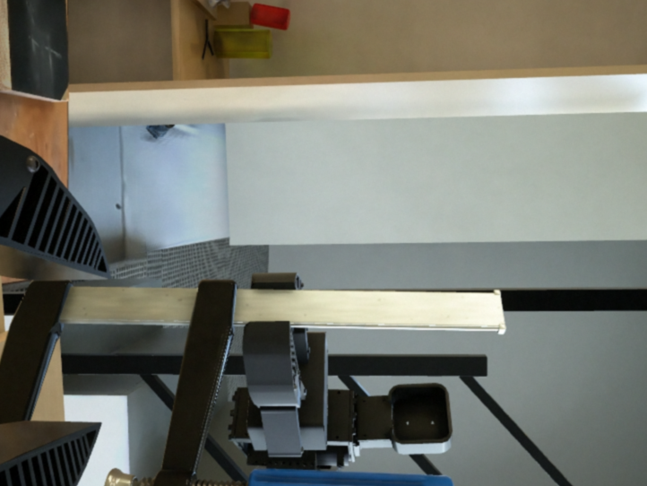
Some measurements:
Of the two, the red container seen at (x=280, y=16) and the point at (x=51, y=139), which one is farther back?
The red container seen at (x=280, y=16).
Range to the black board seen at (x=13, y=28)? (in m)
Around 0.532 metres.
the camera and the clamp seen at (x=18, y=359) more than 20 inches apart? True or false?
False.
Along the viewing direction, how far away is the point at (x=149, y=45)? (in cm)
Around 172.8 centimetres.
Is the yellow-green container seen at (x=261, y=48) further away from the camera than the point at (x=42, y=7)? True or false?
True.
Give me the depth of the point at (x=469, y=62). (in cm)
Around 165.1 centimetres.
